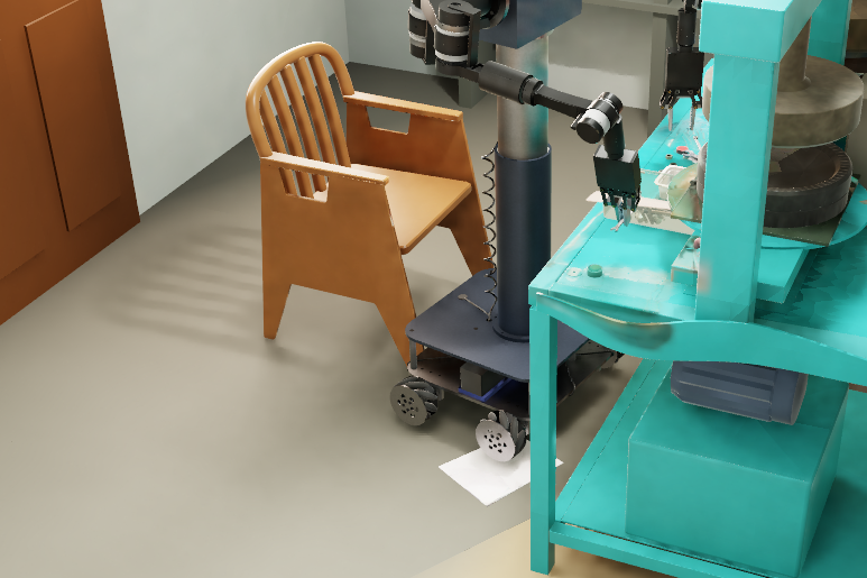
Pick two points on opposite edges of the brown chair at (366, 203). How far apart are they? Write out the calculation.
Actual size ~ 73.1 cm
Edge pixels: (261, 212), (478, 194)
Size in the image = sqrt((478 - 261)**2 + (212 - 194)**2) = 218 px
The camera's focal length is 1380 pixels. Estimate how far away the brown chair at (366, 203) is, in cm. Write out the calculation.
Depth = focal length * actual size / size in the image = 1380 * 73.1 / 218 = 462.7 cm
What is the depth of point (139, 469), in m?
3.974
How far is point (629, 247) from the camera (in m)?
3.309
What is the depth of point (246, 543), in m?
3.707
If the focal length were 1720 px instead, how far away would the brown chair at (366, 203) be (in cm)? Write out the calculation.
Depth = focal length * actual size / size in the image = 1720 * 73.1 / 218 = 576.8 cm
